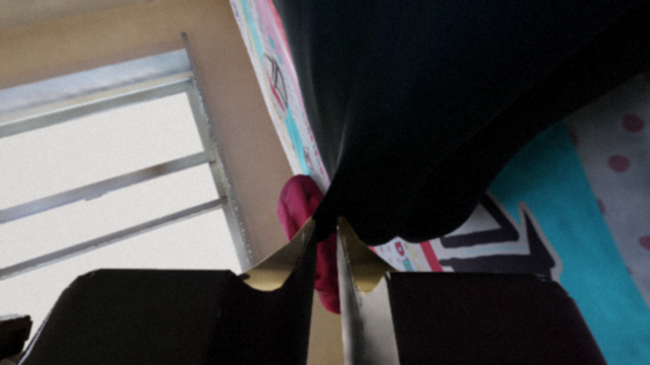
The spot at (296, 117) sits 730 mm from the camera.
The camera sees the spot at (275, 329) at a depth of 61 mm.
Comparing the spot at (122, 23) with the spot at (530, 51), the object at greater depth is the spot at (122, 23).
